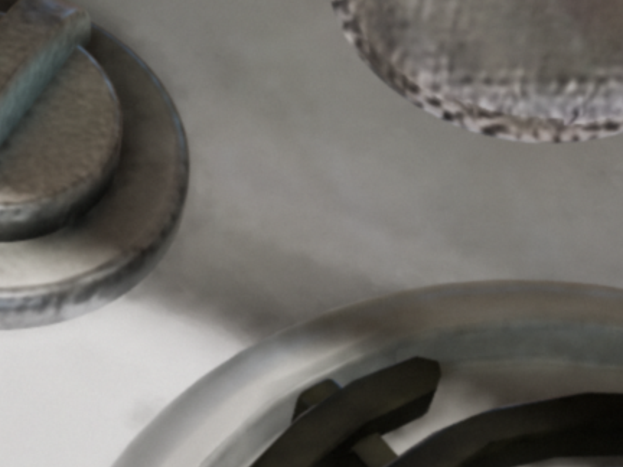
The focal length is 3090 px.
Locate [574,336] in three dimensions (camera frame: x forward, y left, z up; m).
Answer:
(0.387, -0.033, -0.013)

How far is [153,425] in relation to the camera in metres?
0.369

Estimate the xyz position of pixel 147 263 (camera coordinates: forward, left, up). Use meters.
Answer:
(0.392, 0.021, -0.004)

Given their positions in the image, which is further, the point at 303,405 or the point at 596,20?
the point at 303,405

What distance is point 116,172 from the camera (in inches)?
15.63

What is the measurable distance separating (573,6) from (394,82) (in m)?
0.021

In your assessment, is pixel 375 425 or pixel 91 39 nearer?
pixel 375 425

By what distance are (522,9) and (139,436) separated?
0.074 m

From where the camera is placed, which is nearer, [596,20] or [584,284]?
[596,20]

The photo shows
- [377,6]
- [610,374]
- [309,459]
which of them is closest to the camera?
[377,6]

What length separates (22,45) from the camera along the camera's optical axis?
0.388 m

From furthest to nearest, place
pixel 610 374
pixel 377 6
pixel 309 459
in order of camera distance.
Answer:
pixel 610 374, pixel 309 459, pixel 377 6

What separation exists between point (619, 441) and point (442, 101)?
57mm

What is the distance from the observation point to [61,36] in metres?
0.395

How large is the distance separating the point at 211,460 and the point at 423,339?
0.034m

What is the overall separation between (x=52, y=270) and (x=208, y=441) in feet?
0.115

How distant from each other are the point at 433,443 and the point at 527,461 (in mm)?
14

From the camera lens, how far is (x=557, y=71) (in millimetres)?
340

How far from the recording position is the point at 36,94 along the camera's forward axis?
394 millimetres

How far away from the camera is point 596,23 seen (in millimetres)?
337

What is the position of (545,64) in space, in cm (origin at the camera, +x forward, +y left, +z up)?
(33.9, -2.6, 1.9)

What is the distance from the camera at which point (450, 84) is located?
0.339 m

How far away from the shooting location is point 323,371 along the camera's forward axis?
0.375 m
